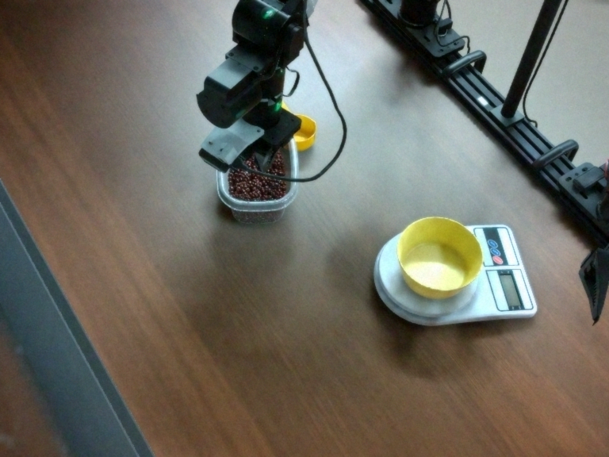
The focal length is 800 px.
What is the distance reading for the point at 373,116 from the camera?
1.348 m

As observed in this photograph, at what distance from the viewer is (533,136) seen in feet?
4.304

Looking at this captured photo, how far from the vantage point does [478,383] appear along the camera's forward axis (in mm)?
1091

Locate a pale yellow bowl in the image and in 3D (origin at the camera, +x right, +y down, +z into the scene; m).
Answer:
[451,267], at (0.209, 0.056, 1.142)

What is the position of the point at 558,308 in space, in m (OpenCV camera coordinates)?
(0.367, 0.115, 1.160)

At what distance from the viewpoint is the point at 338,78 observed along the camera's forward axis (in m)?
1.394

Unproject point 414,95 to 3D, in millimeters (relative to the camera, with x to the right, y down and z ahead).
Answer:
(189, -228, 1378)

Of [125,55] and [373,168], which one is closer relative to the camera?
[373,168]

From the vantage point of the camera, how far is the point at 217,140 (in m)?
1.071

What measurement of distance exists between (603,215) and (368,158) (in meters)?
0.368

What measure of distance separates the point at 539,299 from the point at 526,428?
199 millimetres

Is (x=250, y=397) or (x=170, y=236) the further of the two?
(x=170, y=236)

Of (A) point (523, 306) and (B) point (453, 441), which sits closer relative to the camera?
(B) point (453, 441)

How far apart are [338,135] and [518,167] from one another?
298mm

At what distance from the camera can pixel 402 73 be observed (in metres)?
1.406

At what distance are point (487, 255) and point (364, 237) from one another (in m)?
0.183

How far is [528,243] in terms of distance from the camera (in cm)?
122.0

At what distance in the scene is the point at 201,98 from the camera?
990 millimetres
